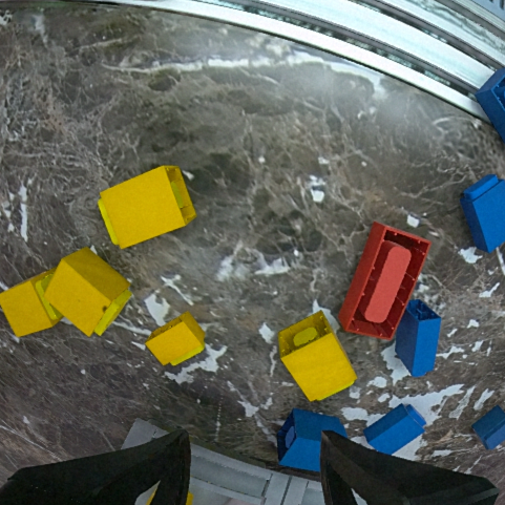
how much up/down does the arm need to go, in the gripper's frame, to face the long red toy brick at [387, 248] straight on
up: 3.0 inches

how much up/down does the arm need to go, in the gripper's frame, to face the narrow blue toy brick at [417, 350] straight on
up: 0.6 inches

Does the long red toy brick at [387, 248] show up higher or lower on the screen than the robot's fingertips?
higher

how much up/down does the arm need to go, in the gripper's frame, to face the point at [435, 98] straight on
up: 6.7 inches

